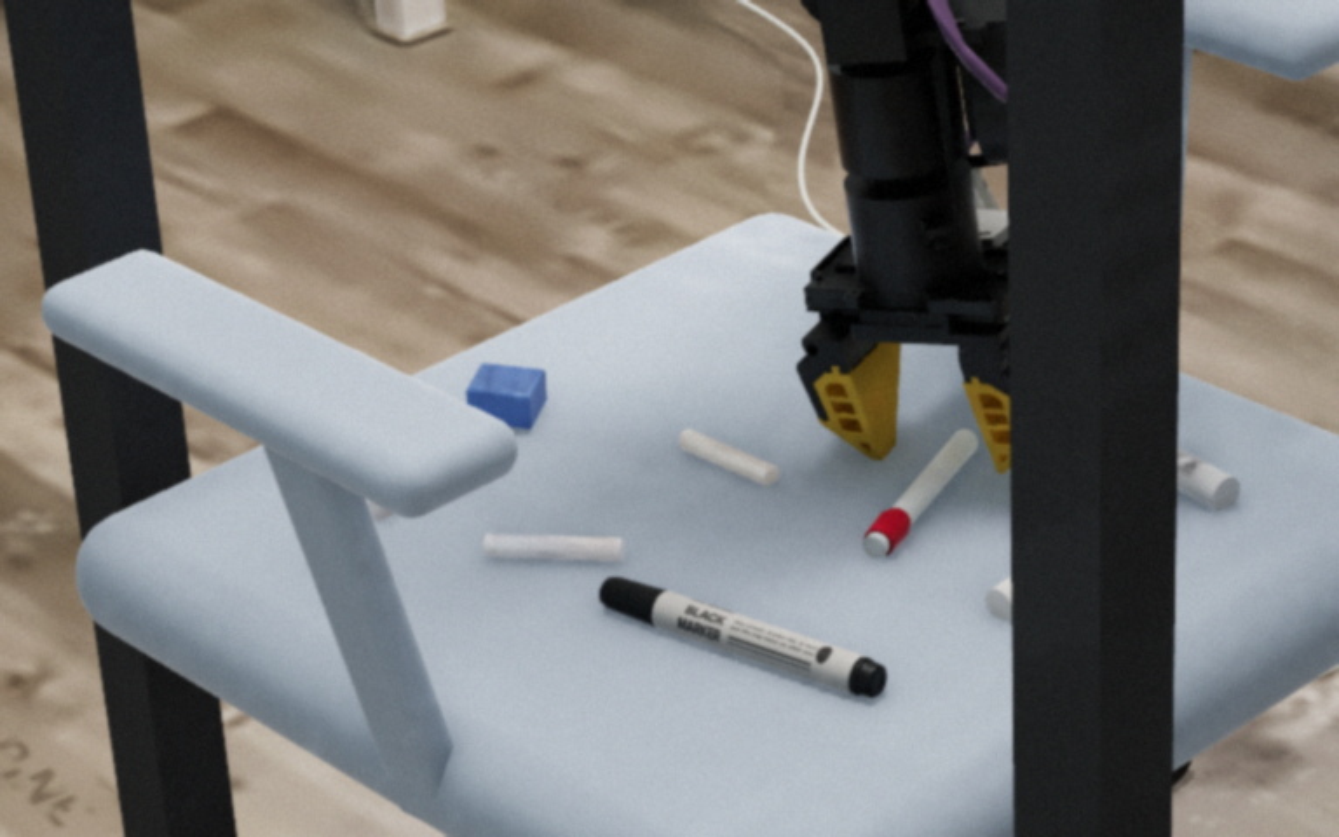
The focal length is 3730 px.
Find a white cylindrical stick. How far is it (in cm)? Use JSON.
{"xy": [550, 548], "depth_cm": 165.0}
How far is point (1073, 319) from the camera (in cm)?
127.7
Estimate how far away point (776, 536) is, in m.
1.66
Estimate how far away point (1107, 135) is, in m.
1.24
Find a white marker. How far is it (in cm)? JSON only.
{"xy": [710, 618], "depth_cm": 157.9}
